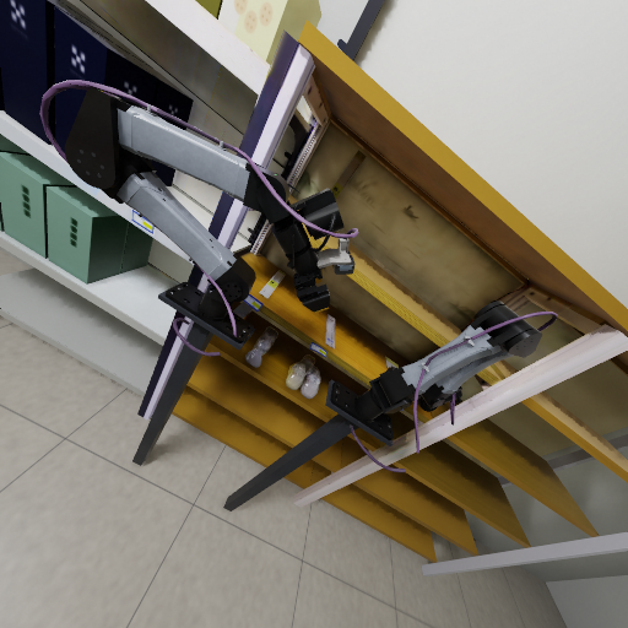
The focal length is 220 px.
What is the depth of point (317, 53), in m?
0.383
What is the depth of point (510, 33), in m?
0.572
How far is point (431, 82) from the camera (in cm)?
63.9
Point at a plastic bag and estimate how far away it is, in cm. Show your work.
Position in the image: (309, 385)
Opposite edges: (306, 398), (316, 368)
Span in pixels = sqrt((316 - 306)^2 + (398 - 368)^2) = 32 px
Real span ≈ 13.1 cm
Distance = focal length * real span / span in pixels = 220 * 13.1 / 32 = 90.1 cm
